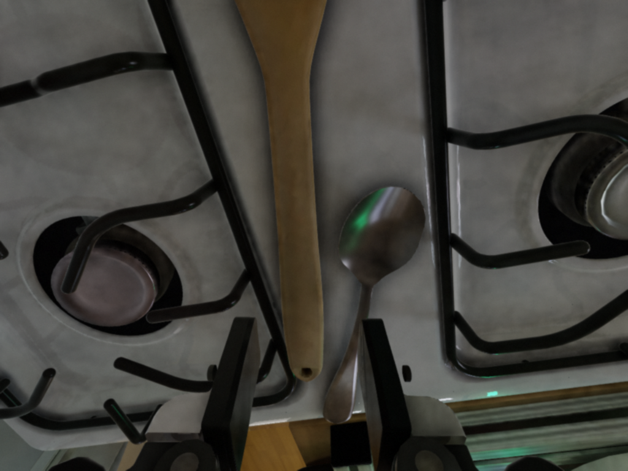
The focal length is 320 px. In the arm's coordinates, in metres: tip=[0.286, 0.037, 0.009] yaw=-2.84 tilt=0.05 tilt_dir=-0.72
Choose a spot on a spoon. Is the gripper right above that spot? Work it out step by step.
Spoon: at (376, 251)
Where the gripper would land: (313, 247)
Error right in the picture ~ 0.036 m
Error up in the picture ~ -0.009 m
Picture right, in the arm's axes = (cos(yaw), sin(yaw)) = (cos(-2.84), sin(-2.84)) = (-0.955, -0.297)
Picture up, in the arm's axes = (-sin(yaw), cos(yaw)) = (0.297, -0.955)
Move = error right * picture right + error up * picture up = 0.036 * (-0.955, -0.297) + (-0.009) * (0.297, -0.955) = (-0.037, -0.002) m
Target = tip + move = (0.286, 0.037) + (-0.037, -0.002) = (0.249, 0.035) m
Distance to move = sqrt((-0.037)**2 + (-0.002)**2) = 0.037 m
Lined up (within 0.02 m)? 0.037 >= 0.02, so no
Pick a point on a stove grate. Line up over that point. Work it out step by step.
Stove grate: at (189, 96)
Where the gripper would land: (313, 247)
Error right in the picture ~ -0.056 m
Error up in the picture ~ 0.070 m
Picture right, in the arm's axes = (cos(yaw), sin(yaw)) = (cos(-2.84), sin(-2.84)) = (-0.955, -0.297)
Picture up, in the arm's axes = (-sin(yaw), cos(yaw)) = (0.297, -0.955)
Move = error right * picture right + error up * picture up = -0.056 * (-0.955, -0.297) + 0.070 * (0.297, -0.955) = (0.074, -0.050) m
Target = tip + move = (0.286, 0.037) + (0.074, -0.050) = (0.360, -0.013) m
Distance to move = sqrt(0.074**2 + (-0.050)**2) = 0.089 m
Lined up already (within 0.02 m)? 0.089 >= 0.02, so no
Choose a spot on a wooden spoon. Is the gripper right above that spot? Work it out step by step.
Wooden spoon: at (286, 61)
Where the gripper would land: (313, 247)
Error right in the picture ~ -0.010 m
Error up in the picture ~ 0.084 m
Picture right, in the arm's axes = (cos(yaw), sin(yaw)) = (cos(-2.84), sin(-2.84)) = (-0.955, -0.297)
Picture up, in the arm's axes = (-sin(yaw), cos(yaw)) = (0.297, -0.955)
Move = error right * picture right + error up * picture up = -0.010 * (-0.955, -0.297) + 0.084 * (0.297, -0.955) = (0.034, -0.077) m
Target = tip + move = (0.286, 0.037) + (0.034, -0.077) = (0.320, -0.040) m
Distance to move = sqrt(0.034**2 + (-0.077)**2) = 0.084 m
Lined up (within 0.02 m)? 0.084 >= 0.02, so no
